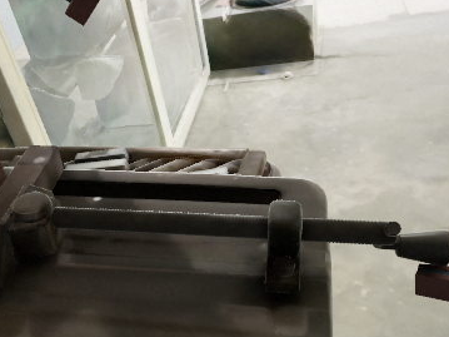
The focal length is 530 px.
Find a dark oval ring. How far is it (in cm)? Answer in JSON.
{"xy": [274, 1], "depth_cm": 184.4}
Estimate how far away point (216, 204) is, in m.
0.44
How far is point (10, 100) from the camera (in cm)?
80.3
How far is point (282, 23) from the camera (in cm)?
186.2
